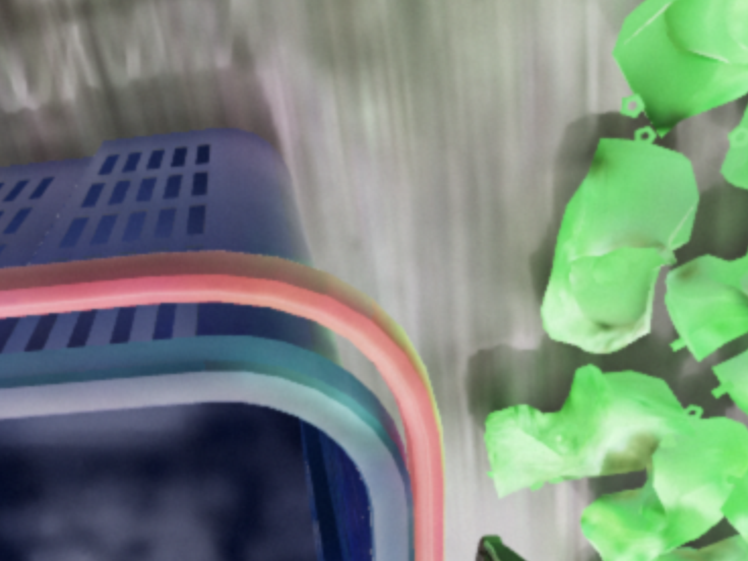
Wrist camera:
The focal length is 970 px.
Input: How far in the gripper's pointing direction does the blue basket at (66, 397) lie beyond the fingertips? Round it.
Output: about 3 centimetres
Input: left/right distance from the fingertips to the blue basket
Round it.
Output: left 2 centimetres
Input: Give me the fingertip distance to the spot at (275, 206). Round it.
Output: about 12 centimetres
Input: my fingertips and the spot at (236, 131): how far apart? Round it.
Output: about 17 centimetres
